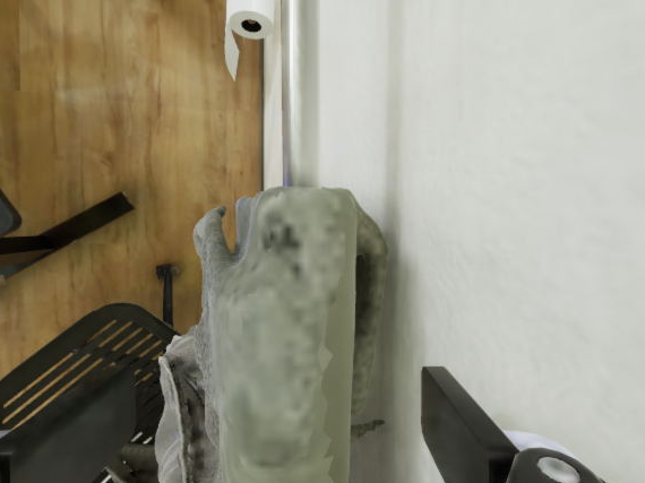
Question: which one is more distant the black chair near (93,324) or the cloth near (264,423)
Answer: the black chair

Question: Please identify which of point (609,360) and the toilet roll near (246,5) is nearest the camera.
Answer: point (609,360)

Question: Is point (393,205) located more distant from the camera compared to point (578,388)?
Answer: yes

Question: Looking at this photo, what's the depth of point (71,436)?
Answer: 2.7 inches

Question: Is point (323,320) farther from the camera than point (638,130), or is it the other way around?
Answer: point (323,320)

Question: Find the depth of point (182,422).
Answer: 16.2 inches

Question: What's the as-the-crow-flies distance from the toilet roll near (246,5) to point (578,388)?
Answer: 33.6 inches

